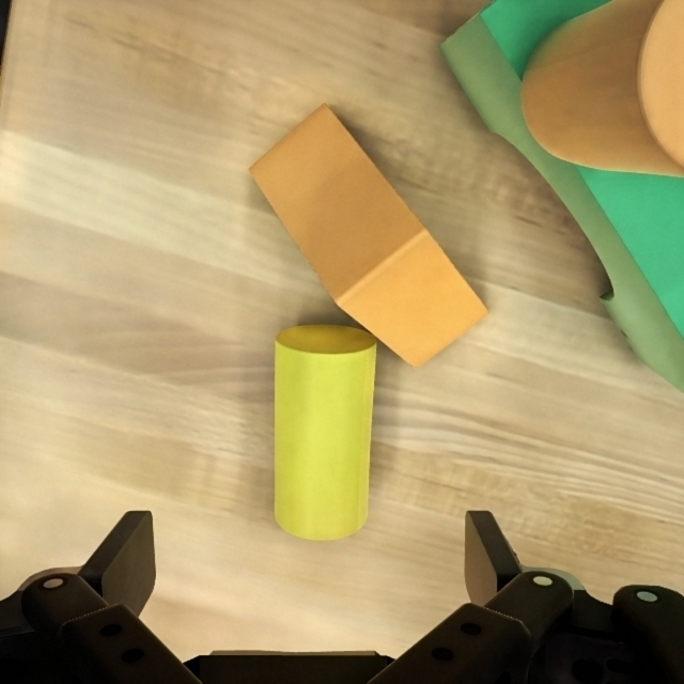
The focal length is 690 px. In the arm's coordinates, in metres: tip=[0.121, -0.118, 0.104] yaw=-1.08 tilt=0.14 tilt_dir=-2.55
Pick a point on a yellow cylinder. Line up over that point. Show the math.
Yellow cylinder: at (320, 488)
Where the gripper would land: (316, 439)
Offset right in the picture: about 0.001 m
Offset up in the picture: about -0.020 m
Picture right, in the arm's axes = (cos(yaw), sin(yaw)) = (cos(-1.08), sin(-1.08)) = (0.471, -0.882)
Picture up, in the arm's axes = (-sin(yaw), cos(yaw)) = (0.882, 0.471)
Move = offset right * picture right + offset up * picture up = 0.001 * (0.471, -0.882) + (-0.020) * (0.882, 0.471) = (-0.017, -0.010) m
Target = tip + move = (0.121, -0.118) + (-0.017, -0.010) = (0.104, -0.128) m
Distance to move = sqrt((-0.017)^2 + (-0.010)^2) = 0.01972 m
Already lined up (within 0.02 m)? 0.01972 < 0.02, so yes
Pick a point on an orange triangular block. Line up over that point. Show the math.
Orange triangular block: at (358, 246)
Where the gripper would land: (316, 439)
Offset right in the picture: about 0.014 m
Offset up in the picture: about 0.072 m
Picture right, in the arm's axes = (cos(yaw), sin(yaw)) = (cos(-1.08), sin(-1.08)) = (0.471, -0.882)
Picture up, in the arm's axes = (-sin(yaw), cos(yaw)) = (0.882, 0.471)
Move = offset right * picture right + offset up * picture up = 0.014 * (0.471, -0.882) + 0.072 * (0.882, 0.471) = (0.070, 0.022) m
Target = tip + move = (0.121, -0.118) + (0.070, 0.022) = (0.191, -0.096) m
Distance to move = sqrt(0.070^2 + 0.022^2) = 0.073 m
Already lined up (within 0.02 m)? 0.073 >= 0.02, so no
